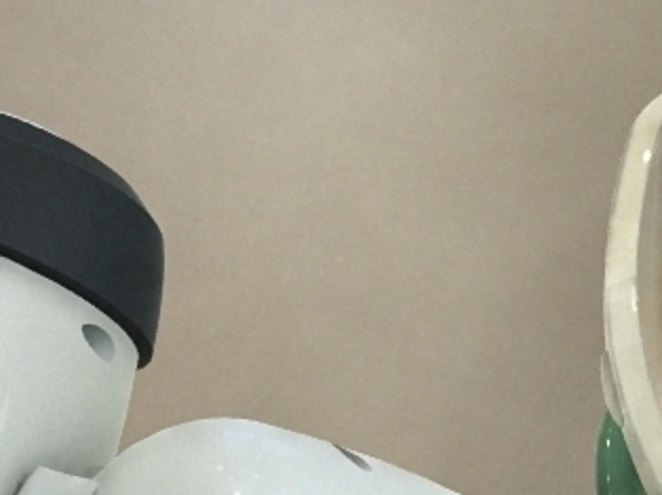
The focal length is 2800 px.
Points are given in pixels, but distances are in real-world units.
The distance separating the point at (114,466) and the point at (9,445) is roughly 26 mm.
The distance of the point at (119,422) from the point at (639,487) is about 600 mm.
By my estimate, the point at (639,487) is 1276 mm from the camera.
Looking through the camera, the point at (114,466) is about 673 mm away.
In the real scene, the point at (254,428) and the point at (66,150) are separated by 90 mm, point to point.
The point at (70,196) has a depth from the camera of 694 mm.
